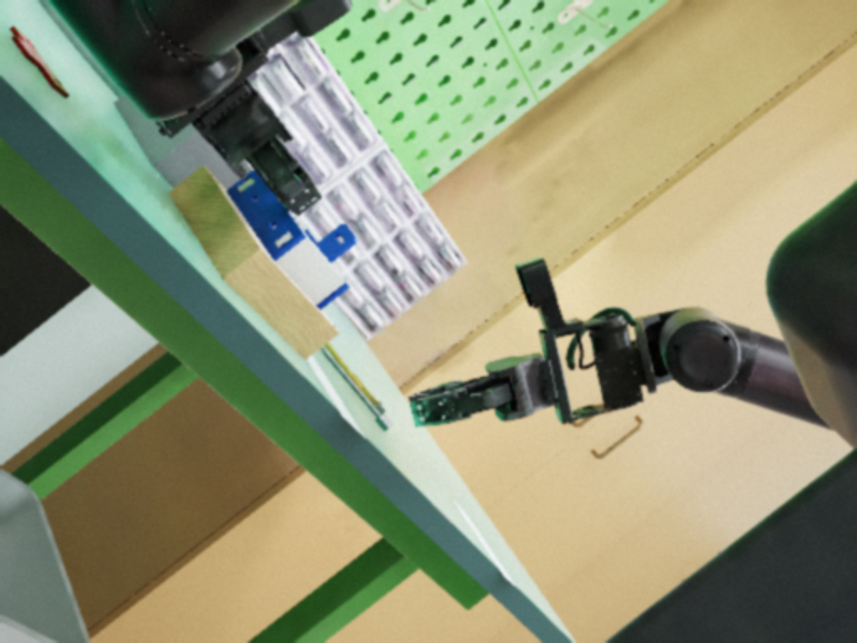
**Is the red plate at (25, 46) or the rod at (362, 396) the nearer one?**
The red plate.

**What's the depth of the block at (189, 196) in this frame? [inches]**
41.0 in.

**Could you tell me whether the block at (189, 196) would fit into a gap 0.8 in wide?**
Nope.

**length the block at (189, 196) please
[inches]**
7.6 in.

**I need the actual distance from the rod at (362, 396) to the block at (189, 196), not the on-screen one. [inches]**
13.0 in.

